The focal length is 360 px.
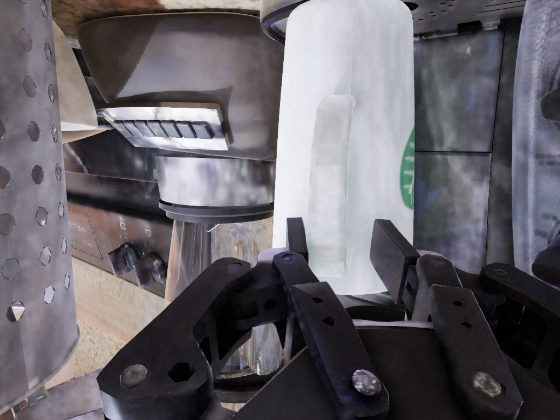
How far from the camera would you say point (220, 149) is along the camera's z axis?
30.4cm

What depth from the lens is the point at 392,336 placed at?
0.310 feet

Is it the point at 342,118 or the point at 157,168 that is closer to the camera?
the point at 342,118

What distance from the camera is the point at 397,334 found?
95 millimetres

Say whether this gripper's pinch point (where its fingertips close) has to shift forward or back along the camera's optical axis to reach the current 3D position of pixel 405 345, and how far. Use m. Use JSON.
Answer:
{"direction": "back", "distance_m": 0.081}

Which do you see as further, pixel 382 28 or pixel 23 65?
pixel 382 28

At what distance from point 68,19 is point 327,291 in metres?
0.299

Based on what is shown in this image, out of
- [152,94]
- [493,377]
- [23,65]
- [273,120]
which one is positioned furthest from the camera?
[273,120]

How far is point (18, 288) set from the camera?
4.80 inches

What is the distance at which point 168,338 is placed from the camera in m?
0.088

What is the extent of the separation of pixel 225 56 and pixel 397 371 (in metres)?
0.235

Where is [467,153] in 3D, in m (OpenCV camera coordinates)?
(0.125, -0.037, 0.242)

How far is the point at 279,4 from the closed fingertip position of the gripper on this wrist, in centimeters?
13.0

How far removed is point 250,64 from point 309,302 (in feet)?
0.698

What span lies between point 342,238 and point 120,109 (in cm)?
23.1

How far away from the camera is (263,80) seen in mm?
273

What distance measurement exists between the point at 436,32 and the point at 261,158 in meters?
0.169

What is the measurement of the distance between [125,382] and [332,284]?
0.131 meters

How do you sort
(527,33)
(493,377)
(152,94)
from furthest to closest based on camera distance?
(152,94) → (527,33) → (493,377)

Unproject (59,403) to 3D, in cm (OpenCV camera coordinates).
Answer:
(-8.8, 7.7, 14.5)

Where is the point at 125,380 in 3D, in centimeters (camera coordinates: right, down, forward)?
(-3.2, 3.5, 7.5)

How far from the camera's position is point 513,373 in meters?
0.085

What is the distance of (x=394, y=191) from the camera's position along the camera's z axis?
0.187m

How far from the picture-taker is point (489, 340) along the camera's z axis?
0.084 m

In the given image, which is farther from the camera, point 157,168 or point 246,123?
point 157,168

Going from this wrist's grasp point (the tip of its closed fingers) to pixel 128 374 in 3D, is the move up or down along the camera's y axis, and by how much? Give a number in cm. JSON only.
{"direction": "down", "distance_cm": 2.2}

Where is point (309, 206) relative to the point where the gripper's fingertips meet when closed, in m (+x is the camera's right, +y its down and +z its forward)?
(-0.015, -0.014, -0.028)
